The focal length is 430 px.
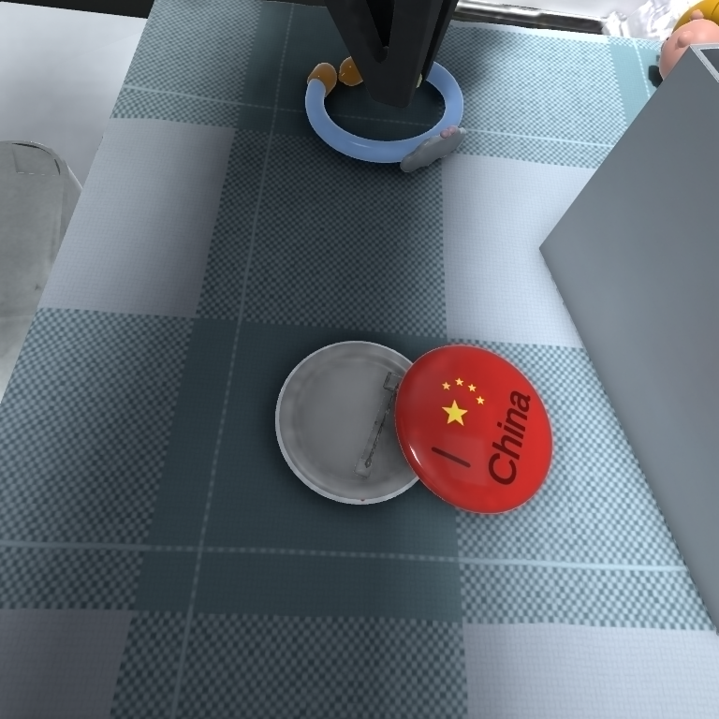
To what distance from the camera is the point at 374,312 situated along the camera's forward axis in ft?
0.431

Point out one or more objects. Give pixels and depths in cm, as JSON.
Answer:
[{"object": "light blue bangle", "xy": [323, 76], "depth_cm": 15.8}, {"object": "red round badge", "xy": [492, 437], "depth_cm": 10.9}]

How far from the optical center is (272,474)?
11.0 cm

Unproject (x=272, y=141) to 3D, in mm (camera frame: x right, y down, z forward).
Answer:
(-31, -78, 155)

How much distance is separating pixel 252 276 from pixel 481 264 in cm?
7.3

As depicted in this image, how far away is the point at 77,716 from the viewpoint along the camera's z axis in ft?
0.289

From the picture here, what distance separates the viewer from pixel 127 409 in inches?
4.45

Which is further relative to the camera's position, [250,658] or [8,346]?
[8,346]

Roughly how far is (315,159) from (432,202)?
0.044 m

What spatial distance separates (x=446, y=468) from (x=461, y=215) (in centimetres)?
8.9

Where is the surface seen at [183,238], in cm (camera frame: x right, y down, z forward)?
(-5.5, -3.8, 13.6)

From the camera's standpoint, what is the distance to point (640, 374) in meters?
0.113

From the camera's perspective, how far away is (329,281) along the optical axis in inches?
5.28

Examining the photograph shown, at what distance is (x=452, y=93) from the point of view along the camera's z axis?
0.163 m

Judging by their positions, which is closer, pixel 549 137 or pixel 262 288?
pixel 262 288

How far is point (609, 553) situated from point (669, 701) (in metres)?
0.031

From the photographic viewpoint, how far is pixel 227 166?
149mm

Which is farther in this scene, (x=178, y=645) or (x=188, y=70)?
(x=188, y=70)
